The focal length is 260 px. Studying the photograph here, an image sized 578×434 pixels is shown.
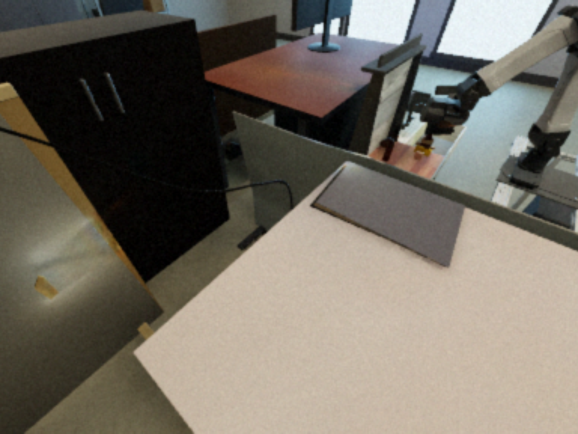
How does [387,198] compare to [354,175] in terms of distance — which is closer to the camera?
[387,198]

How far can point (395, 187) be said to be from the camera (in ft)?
2.307

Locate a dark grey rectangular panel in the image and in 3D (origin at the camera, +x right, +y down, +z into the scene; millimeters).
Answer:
(362, 187), at (186, -77, 699)

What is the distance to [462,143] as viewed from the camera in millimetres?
2285

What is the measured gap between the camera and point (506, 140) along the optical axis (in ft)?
7.661

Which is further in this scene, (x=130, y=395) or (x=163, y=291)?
(x=163, y=291)

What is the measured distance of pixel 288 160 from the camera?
101.7 centimetres

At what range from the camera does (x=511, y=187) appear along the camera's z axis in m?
0.908

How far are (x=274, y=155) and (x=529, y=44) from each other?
2.496 feet

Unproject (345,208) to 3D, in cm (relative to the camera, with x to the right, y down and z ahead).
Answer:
(13.2, -2.1, 64.1)

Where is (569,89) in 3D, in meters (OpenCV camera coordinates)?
(0.730, -0.334, 0.752)

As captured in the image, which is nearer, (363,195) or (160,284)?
(363,195)

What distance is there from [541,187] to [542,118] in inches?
8.34

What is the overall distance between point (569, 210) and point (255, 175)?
1249 millimetres

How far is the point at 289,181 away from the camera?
110.9cm

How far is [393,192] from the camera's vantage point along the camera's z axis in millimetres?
690

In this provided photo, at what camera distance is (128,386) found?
0.956 m

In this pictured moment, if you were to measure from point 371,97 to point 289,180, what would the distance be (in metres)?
0.423
